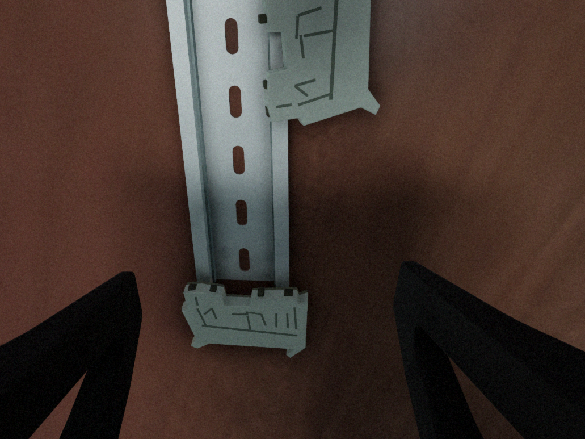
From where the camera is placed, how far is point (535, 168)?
15.2 centimetres

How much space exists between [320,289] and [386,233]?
3.4cm

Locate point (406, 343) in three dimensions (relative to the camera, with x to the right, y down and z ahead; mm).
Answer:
(25, 27, 99)

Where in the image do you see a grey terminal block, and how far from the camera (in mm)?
[244,318], 168 mm

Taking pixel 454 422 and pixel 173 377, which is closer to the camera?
pixel 454 422

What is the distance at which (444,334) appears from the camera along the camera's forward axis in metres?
0.08

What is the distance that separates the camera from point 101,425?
3.29 inches

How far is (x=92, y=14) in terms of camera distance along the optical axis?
13.7 centimetres

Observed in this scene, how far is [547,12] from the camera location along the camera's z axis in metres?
0.13

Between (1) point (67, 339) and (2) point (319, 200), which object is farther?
(2) point (319, 200)

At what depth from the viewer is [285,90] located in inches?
5.11

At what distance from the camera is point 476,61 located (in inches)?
5.47

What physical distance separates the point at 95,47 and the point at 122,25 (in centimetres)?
1.2

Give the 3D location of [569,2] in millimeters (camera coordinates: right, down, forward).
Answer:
(78, -61, 132)

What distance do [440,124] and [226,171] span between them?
73mm

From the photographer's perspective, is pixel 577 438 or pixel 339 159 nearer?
pixel 577 438

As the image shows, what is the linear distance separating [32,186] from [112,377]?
0.11 meters

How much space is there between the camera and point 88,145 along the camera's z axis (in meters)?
0.16
